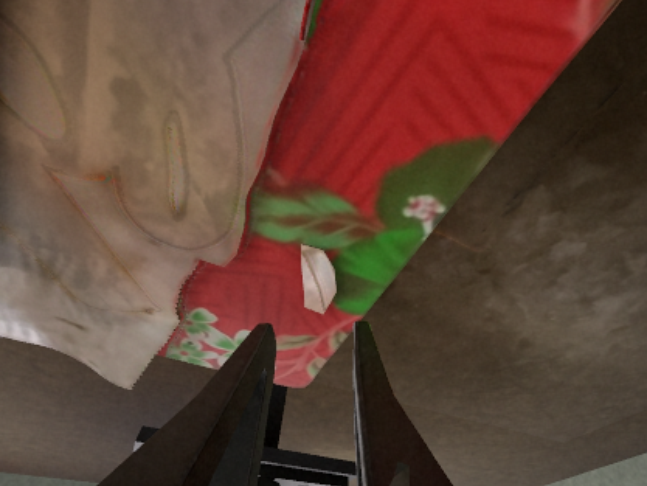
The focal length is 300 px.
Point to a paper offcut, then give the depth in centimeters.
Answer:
[317,264], 12.7 centimeters

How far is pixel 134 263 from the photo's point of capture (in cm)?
13.1

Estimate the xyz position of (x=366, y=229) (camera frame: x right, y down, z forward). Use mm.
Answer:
(18, -5, 117)

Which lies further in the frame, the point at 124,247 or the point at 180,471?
the point at 124,247

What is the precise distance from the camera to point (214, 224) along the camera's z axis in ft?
0.383

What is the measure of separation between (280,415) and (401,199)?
1.039 ft

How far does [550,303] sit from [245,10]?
0.743 meters

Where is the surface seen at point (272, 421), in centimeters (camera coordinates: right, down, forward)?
(-5.2, 19.4, 32.8)

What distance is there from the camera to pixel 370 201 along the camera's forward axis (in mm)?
109

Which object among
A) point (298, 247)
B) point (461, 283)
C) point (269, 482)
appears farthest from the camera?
point (461, 283)

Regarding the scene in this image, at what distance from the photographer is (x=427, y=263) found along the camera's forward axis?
0.548 metres

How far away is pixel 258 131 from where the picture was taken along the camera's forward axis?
0.309 feet

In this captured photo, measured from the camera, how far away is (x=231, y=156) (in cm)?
10.0

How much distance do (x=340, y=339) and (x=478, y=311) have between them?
22.57 inches

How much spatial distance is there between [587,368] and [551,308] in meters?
0.318

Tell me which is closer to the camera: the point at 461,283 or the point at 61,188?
the point at 61,188

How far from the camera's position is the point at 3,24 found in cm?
8.4

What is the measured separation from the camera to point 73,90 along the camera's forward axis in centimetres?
9.2
